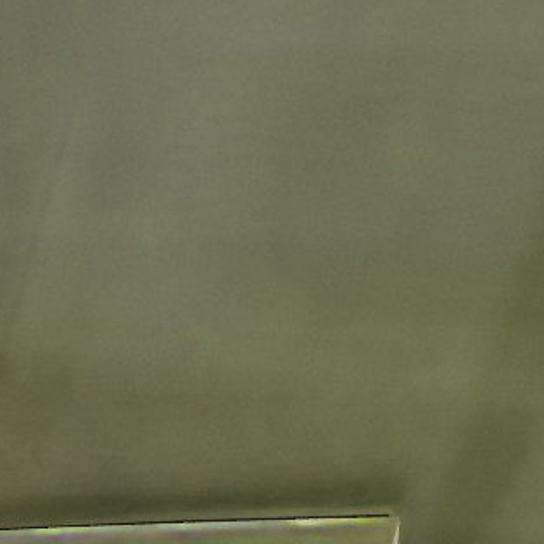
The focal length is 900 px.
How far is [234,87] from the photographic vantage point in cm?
11.7

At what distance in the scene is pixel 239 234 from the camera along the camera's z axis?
12.4 cm

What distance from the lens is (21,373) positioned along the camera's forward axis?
0.12m

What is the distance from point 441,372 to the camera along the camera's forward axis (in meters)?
0.14

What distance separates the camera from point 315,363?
13.3 centimetres

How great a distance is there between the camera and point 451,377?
139mm

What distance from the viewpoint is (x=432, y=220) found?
13.0 centimetres

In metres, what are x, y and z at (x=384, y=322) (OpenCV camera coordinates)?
(0.015, 0.007, 0.133)

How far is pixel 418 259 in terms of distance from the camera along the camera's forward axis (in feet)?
0.43

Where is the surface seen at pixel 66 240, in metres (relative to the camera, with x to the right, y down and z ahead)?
(-0.028, -0.004, 0.119)

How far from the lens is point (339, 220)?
0.415 feet
